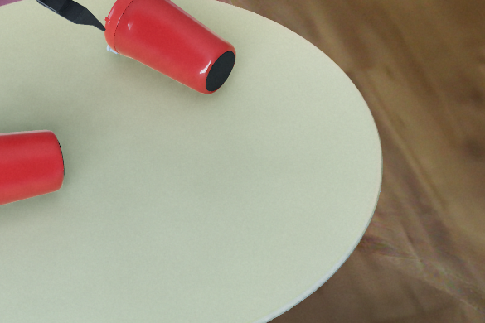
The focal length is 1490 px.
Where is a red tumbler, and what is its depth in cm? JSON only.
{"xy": [149, 31], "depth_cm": 167.3}
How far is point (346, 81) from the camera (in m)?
1.695
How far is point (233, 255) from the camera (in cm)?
148.6
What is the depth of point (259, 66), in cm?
172.2
